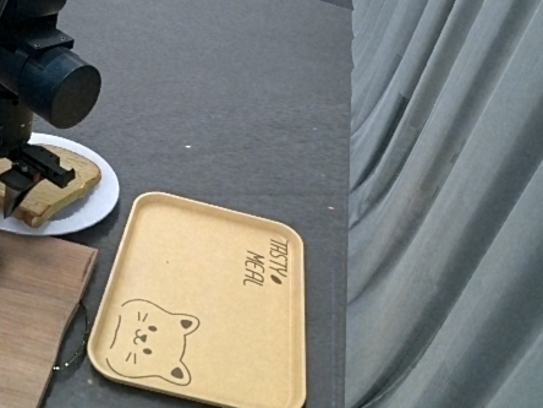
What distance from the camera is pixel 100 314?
699 millimetres

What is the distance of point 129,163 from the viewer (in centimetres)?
93.9

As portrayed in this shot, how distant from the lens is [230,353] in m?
0.730

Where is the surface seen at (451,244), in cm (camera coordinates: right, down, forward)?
(15.1, 3.3, 59.9)

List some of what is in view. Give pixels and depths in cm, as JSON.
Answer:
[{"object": "yellow bear tray", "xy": [187, 313], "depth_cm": 75.5}]

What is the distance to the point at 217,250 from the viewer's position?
0.848 metres

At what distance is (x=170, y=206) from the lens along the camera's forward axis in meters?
0.884

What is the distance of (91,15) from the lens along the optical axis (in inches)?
49.84

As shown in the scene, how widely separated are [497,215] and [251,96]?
2.250 feet

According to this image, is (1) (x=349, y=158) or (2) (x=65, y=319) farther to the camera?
(1) (x=349, y=158)

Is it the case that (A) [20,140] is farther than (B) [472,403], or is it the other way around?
(A) [20,140]

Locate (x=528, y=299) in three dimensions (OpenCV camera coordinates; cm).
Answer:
(16.8, 6.2, 47.3)

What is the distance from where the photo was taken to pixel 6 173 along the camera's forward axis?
0.660 metres

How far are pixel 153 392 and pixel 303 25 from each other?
104.9 cm

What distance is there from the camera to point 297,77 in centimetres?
130.4

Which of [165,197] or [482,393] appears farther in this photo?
[165,197]

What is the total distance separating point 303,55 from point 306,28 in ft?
0.484

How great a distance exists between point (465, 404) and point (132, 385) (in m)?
0.302
